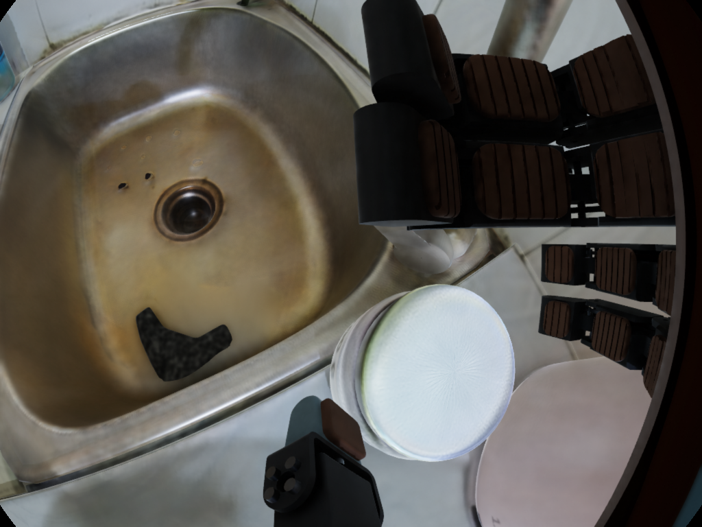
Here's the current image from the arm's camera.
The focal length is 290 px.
I want the one farther from the camera, the spot at (448, 325) or the spot at (401, 276).
the spot at (401, 276)
Can you tell how far the spot at (42, 254) is from the camera? No need to be exact.
20cm
What's the range from the camera to the spot at (465, 320)? No need to be exact.
11cm
distance from camera to the spot at (426, 346)? No need to be exact.
10cm
quick q: the spot at (308, 167) under 77cm from the cam? Answer yes or no.
yes
